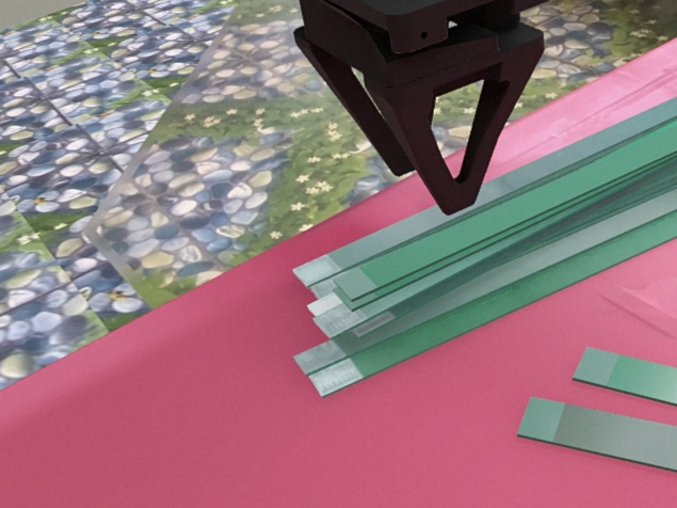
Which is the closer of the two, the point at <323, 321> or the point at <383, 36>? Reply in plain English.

Of the point at <323, 321> and the point at <383, 36>, the one in front from the camera's view is the point at <383, 36>.

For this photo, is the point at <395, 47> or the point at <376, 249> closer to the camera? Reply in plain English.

For the point at <395, 47> versus the point at <376, 249>, closer to the camera is the point at <395, 47>.

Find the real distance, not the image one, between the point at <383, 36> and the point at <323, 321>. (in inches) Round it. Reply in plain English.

Going straight from the point at <383, 36> to the point at <323, 321> covers 5in.

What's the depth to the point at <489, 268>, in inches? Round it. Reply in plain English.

From the viewpoint of this photo, the point at <489, 268> is 15in away.

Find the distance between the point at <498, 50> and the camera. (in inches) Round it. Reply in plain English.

Along the camera's viewing axis, the point at <498, 50> is 12in out.

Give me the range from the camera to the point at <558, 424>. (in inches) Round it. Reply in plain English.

The camera sees the point at <558, 424> at a depth of 13in.

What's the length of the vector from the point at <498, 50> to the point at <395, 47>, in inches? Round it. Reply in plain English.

The direct distance between the point at <498, 50> and the point at <395, 47> works out to 2in.

